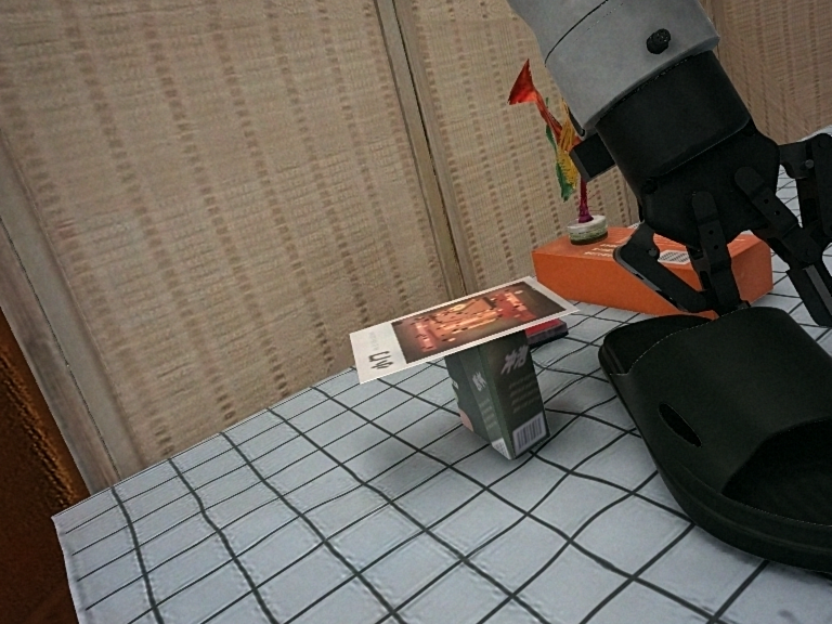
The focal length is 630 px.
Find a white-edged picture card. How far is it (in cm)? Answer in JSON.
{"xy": [522, 302], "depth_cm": 41.5}
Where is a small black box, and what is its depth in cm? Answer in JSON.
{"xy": [509, 423], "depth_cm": 39.5}
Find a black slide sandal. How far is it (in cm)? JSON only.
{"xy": [692, 394], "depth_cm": 33.4}
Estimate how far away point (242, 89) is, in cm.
62.2
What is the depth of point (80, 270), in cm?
53.0
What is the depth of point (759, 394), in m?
0.307
